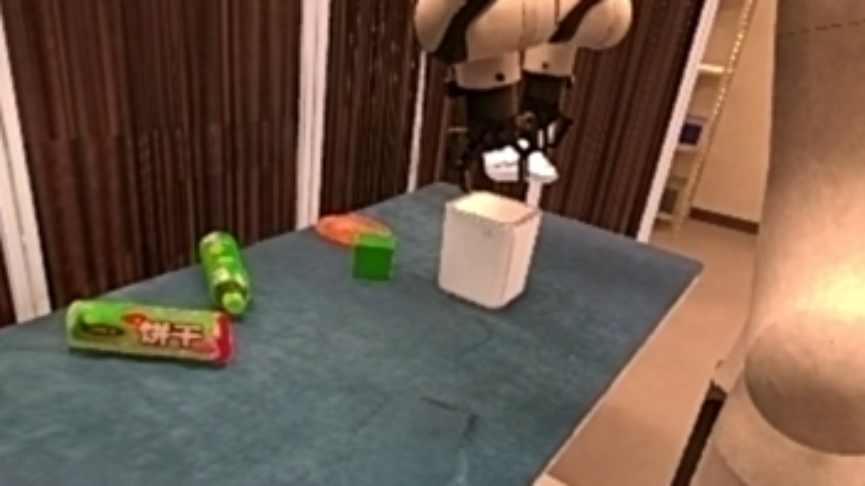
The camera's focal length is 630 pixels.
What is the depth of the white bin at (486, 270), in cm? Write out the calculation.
Real size ≈ 15.5 cm
Edges: (441, 256), (526, 264)
Apparent size = sqrt((526 - 441)^2 + (264 - 256)^2) = 85 px
Distance = focal length * real size / apparent size = 630 * 15.5 / 85 = 114.9 cm
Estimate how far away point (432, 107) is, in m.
1.902
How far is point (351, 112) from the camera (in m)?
1.549
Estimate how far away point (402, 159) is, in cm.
188.4
